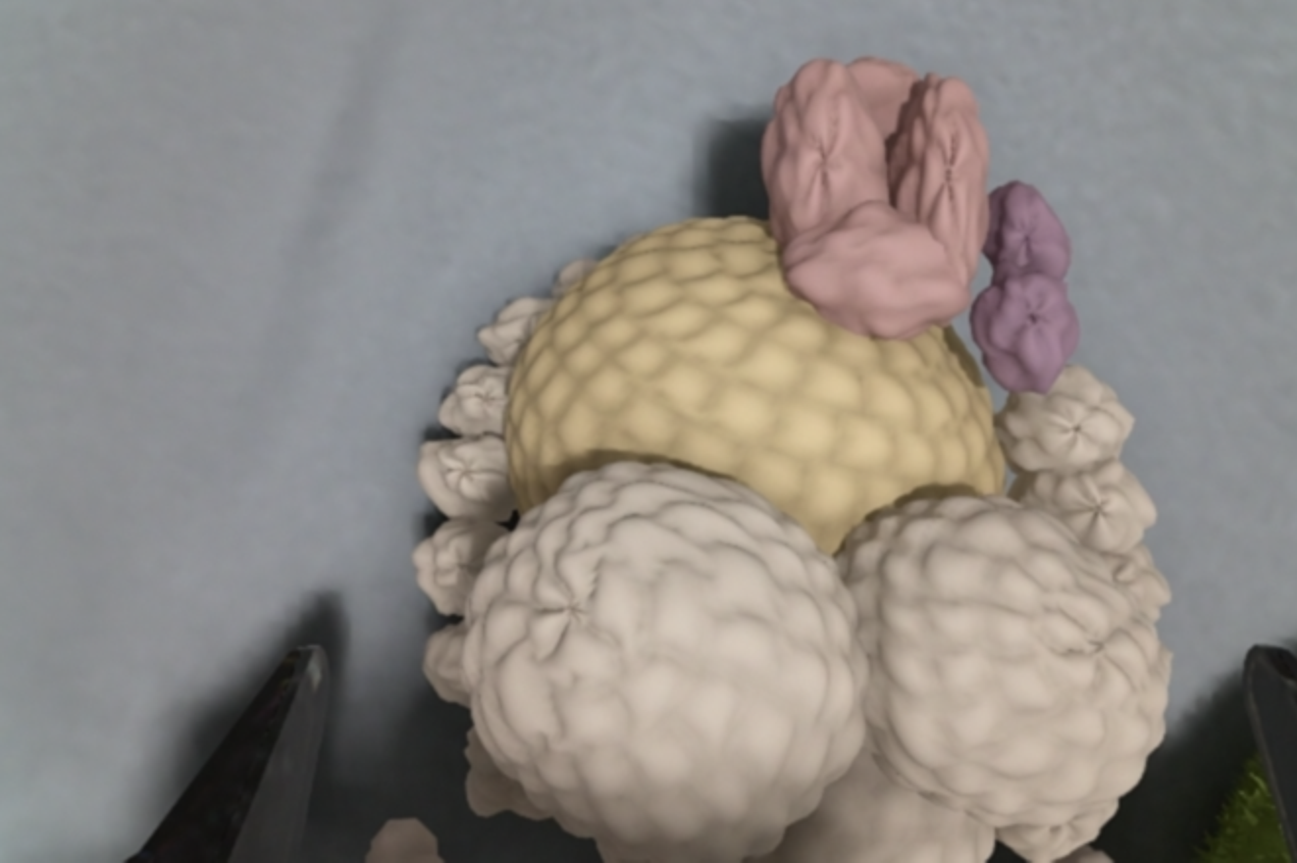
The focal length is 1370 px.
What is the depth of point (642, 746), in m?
0.099
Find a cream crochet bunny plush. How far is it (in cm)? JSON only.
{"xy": [713, 650], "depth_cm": 10.0}
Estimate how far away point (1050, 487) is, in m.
0.132
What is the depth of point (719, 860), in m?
0.105
